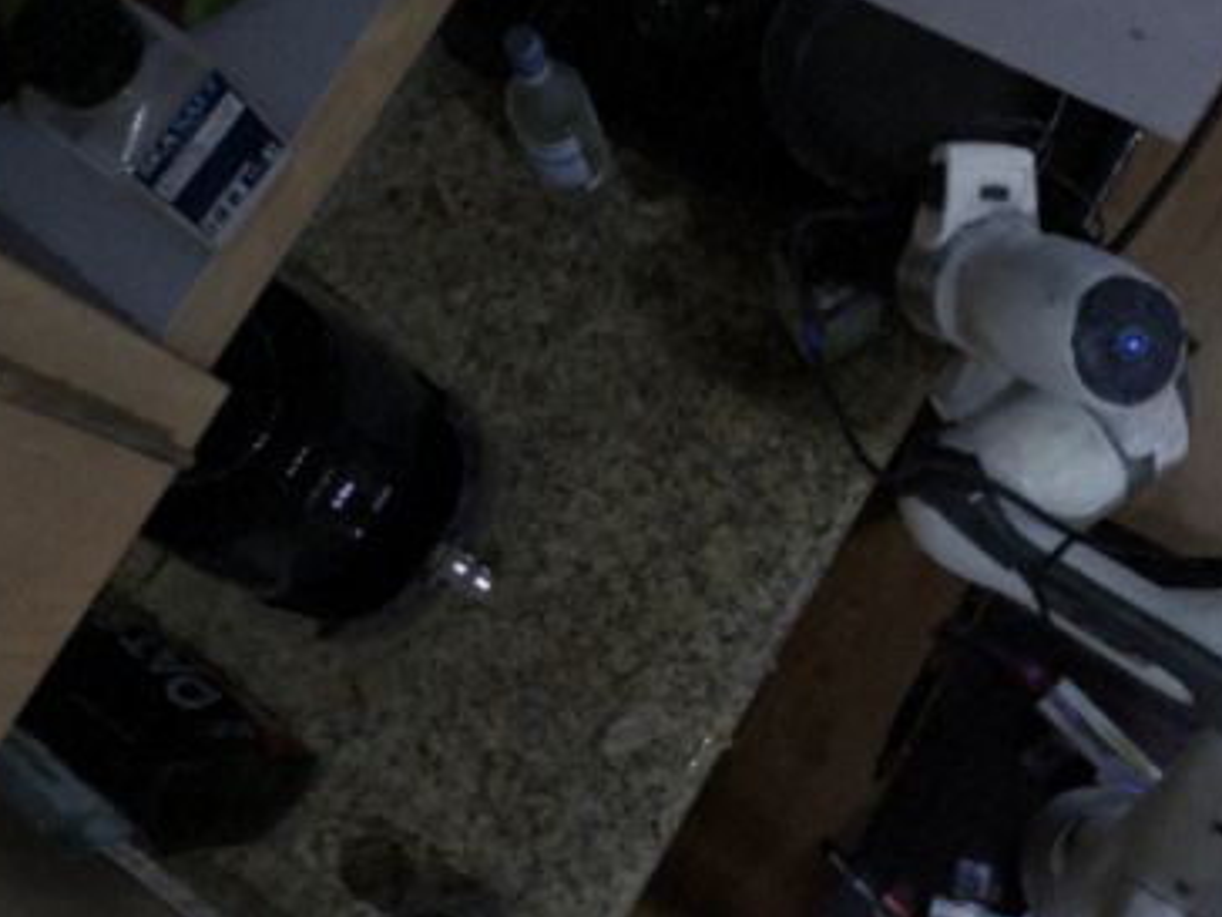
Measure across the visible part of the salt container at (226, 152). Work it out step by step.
True span ~ 7.6 cm
Opposite edges: (114, 182), (214, 54)
Span in the image = sqrt((214 - 114)**2 + (182 - 54)**2) = 162 px
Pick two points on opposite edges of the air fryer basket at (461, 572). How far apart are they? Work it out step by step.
True span ~ 20.8 cm
Opposite edges: (364, 651), (504, 460)
Span in the image = sqrt((504 - 364)**2 + (651 - 460)**2) = 237 px
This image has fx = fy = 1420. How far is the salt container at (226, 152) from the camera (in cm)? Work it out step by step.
Distance from the camera = focal length * true span / span in the image = 1420 * 7.6 / 162 = 66.6 cm
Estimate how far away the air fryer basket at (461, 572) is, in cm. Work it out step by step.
Distance from the camera = focal length * true span / span in the image = 1420 * 20.8 / 237 = 124.6 cm
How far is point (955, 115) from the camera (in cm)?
133.0
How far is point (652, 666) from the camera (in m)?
1.311
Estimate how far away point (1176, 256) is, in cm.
223.6
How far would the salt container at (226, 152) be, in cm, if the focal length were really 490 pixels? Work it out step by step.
Distance from the camera = focal length * true span / span in the image = 490 * 7.6 / 162 = 23.0 cm
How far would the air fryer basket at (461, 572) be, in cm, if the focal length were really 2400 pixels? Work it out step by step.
Distance from the camera = focal length * true span / span in the image = 2400 * 20.8 / 237 = 210.6 cm
